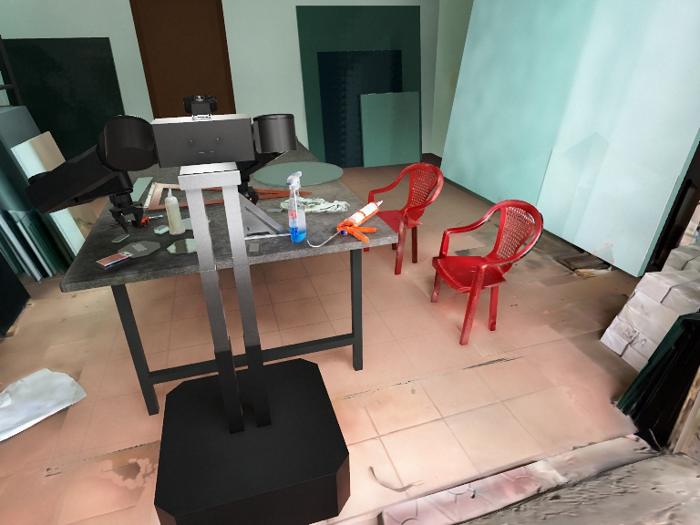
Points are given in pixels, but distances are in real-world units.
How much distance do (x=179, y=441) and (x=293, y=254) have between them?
0.76 metres

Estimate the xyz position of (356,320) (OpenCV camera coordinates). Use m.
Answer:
(0.032, 0.272, 2.080)

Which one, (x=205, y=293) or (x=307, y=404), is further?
(x=307, y=404)

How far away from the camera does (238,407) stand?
4.945 feet

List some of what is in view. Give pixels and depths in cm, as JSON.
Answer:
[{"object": "cream squeeze bottle", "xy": [176, 220], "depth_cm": 182.5}, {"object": "red plastic chair", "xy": [454, 272], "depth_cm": 246.2}, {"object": "white sheet", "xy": [19, 406], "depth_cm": 203.3}, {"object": "grey set square", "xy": [259, 225], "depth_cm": 178.4}, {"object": "reddish-brown triangle square", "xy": [149, 205], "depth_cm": 216.8}]

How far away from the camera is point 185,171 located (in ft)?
3.83

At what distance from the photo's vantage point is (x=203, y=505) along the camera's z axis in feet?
4.28

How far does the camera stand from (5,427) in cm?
191.5

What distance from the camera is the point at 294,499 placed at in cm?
139.1

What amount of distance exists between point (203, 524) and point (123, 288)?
0.89 m

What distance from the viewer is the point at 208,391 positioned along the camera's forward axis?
1.74 meters

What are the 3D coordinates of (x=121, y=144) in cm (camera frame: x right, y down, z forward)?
(-59.4, -30.7, 115.0)

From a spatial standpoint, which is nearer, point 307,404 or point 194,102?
point 194,102

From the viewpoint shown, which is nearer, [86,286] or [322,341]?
[86,286]

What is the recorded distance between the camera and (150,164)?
1.25 m

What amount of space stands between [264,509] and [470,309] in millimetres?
1375

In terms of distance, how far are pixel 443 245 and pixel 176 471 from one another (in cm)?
180.0

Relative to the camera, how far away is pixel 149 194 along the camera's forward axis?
7.576 feet
